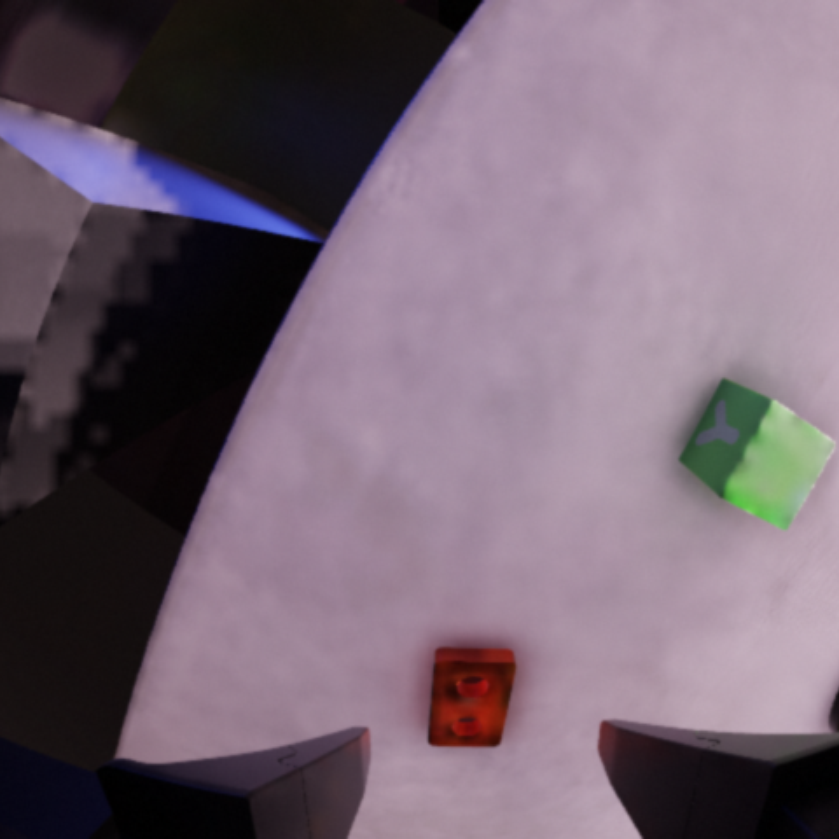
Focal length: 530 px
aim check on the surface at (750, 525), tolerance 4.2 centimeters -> no
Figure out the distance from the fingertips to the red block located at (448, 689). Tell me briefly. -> The fingertips are 3.2 centimeters from the red block located at (448, 689).
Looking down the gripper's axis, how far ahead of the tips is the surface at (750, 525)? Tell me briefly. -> About 1.8 centimeters.
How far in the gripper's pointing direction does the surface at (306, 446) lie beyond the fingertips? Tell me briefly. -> Looks like 1.0 centimeters.
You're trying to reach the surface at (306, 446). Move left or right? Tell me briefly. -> For the surface at (306, 446), it's left.
